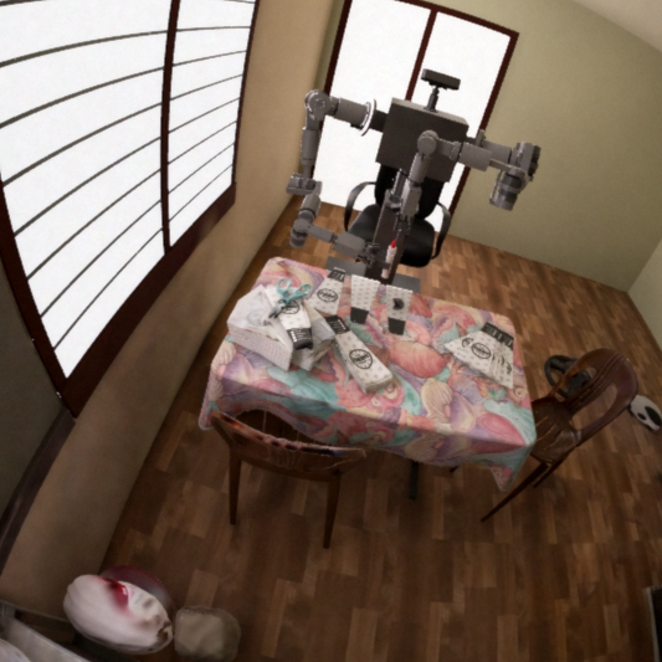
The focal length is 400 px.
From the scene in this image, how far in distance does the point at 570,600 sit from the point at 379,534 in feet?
3.423

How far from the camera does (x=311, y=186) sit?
5.141ft

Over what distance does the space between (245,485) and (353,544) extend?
0.539m

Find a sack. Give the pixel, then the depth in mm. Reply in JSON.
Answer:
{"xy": [198, 639], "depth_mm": 871}

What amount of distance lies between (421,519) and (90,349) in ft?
5.001

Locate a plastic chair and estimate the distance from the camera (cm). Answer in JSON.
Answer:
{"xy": [625, 378], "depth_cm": 136.5}

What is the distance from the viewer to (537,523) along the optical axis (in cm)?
168.4

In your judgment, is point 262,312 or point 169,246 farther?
point 169,246

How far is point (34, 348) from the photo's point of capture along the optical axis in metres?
0.789

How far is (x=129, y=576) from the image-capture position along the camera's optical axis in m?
1.038

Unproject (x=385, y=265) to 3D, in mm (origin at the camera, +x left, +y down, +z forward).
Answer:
(-192, -231, 1369)

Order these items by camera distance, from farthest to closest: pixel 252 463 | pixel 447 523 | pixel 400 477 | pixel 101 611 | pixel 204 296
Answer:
pixel 204 296 > pixel 400 477 > pixel 447 523 > pixel 252 463 > pixel 101 611

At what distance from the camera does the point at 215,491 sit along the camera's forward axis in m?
1.615

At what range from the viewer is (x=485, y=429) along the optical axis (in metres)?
1.163

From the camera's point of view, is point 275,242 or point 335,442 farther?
point 275,242

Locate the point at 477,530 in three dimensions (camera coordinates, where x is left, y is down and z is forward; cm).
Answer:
(-67.4, 97.5, 164.4)

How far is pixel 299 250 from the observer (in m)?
3.038

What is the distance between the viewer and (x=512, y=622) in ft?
4.275

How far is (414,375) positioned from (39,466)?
1.171m
